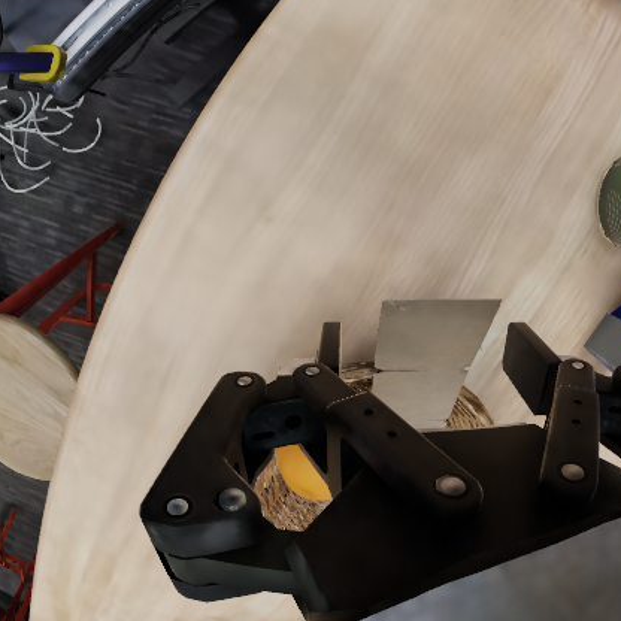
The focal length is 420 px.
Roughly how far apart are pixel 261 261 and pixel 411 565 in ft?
0.602

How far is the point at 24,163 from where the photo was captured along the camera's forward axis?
1.072 meters

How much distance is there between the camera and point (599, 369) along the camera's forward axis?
0.893 feet

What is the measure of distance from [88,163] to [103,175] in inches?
2.57

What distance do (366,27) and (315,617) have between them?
0.235 m

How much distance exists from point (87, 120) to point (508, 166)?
4.102 ft

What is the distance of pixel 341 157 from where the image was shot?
206 mm

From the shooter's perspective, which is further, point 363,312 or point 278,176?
point 363,312

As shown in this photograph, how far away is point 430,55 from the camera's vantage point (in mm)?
188

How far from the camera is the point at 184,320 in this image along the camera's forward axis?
0.232 metres

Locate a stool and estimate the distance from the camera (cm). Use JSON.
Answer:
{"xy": [12, 421], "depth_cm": 60.0}

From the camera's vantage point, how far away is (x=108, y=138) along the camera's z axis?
42.38 inches

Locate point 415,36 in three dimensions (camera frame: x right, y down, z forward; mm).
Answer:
(53, -146, 184)

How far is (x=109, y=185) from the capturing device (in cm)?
112.9

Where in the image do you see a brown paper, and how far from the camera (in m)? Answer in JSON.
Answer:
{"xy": [438, 342], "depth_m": 0.161}

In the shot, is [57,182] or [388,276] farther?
[57,182]

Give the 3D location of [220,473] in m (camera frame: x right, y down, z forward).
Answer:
(-0.019, 0.033, 0.078)

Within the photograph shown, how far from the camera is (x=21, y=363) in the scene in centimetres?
56.2
